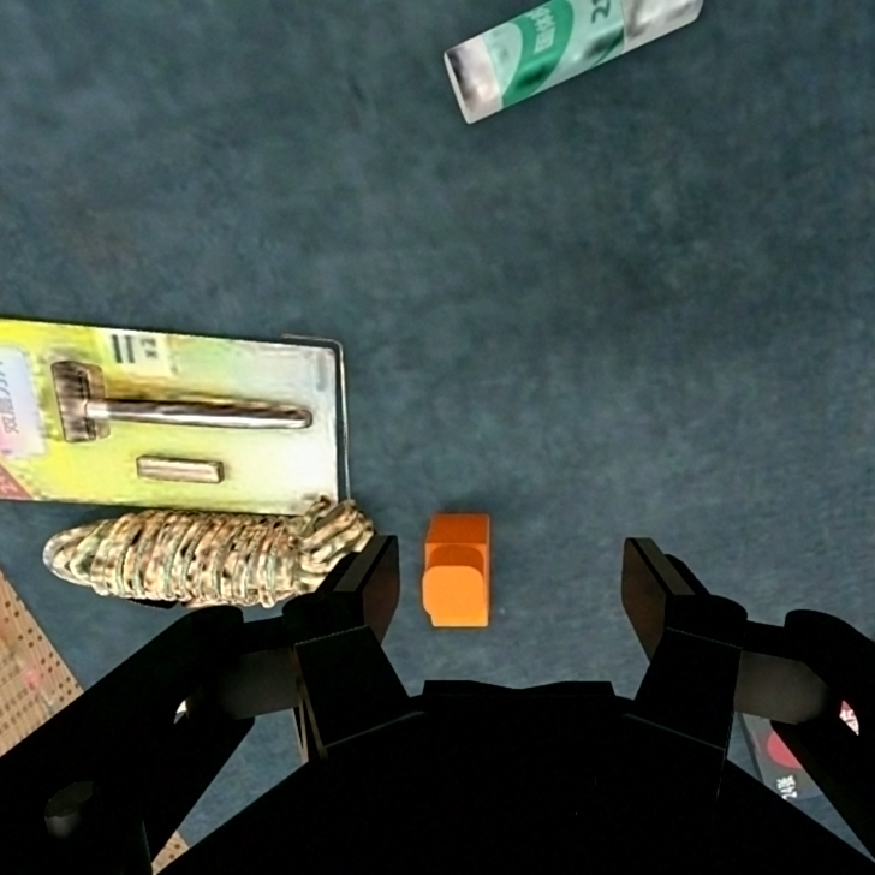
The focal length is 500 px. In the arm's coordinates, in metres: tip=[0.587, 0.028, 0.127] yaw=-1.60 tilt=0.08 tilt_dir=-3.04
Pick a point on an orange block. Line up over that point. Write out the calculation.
Orange block: at (458, 583)
Going straight down, the gripper lands at: (505, 446)
Error right in the picture ≈ -0.023 m
Error up in the picture ≈ -0.052 m
Picture right, in the arm's axes = (cos(yaw), sin(yaw)) = (cos(-1.60), sin(-1.60)) = (-0.029, -1.000)
Picture up, in the arm's axes = (-sin(yaw), cos(yaw)) = (1.000, -0.029)
Move = error right · picture right + error up · picture up = -0.023 · (-0.029, -1.000) + (-0.052) · (1.000, -0.029) = (-0.051, 0.025) m
Goal = tip + move = (0.587, 0.028) + (-0.051, 0.025) = (0.536, 0.053) m
Distance to move = √((-0.051)² + 0.025²) = 0.057 m
Already lined up (within 0.02 m)? 0.057 ≥ 0.02, so no
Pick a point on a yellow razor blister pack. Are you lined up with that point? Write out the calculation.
Yellow razor blister pack: at (225, 436)
Going straight down, the gripper lands at: (505, 446)
Error right in the picture ≈ -0.146 m
Error up in the picture ≈ 0.006 m
Picture right, in the arm's axes = (cos(yaw), sin(yaw)) = (cos(-1.60), sin(-1.60)) = (-0.029, -1.000)
Picture up, in the arm's axes = (-sin(yaw), cos(yaw)) = (1.000, -0.029)
Move = error right · picture right + error up · picture up = -0.146 · (-0.029, -1.000) + 0.006 · (1.000, -0.029) = (0.010, 0.146) m
Goal = tip + move = (0.587, 0.028) + (0.010, 0.146) = (0.597, 0.174) m
Distance to move = √(0.010² + 0.146²) = 0.146 m
Lined up (within 0.02 m)? 0.146 ≥ 0.02, so no
